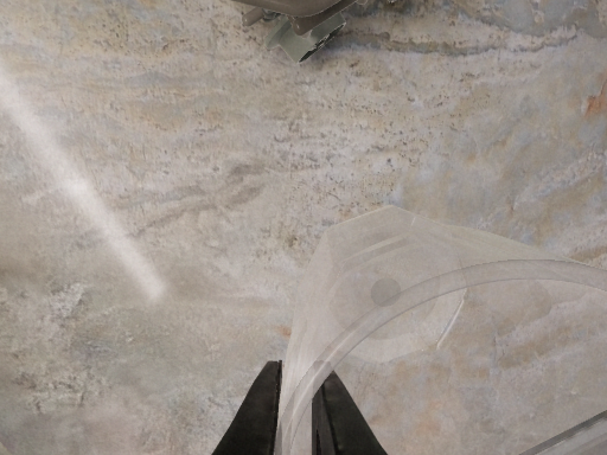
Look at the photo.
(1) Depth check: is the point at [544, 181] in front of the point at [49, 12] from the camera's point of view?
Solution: Nope
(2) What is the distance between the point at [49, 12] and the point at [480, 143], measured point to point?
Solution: It's about 21 centimeters.
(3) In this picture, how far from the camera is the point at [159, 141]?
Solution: It's about 19 centimeters away.
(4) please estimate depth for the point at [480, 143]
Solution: Estimated at 20 centimeters.
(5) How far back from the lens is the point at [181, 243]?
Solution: 21 centimeters.
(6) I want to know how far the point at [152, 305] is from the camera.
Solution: I'd say 21 centimeters.
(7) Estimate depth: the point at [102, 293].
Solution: The point at [102, 293] sits about 21 centimeters away.
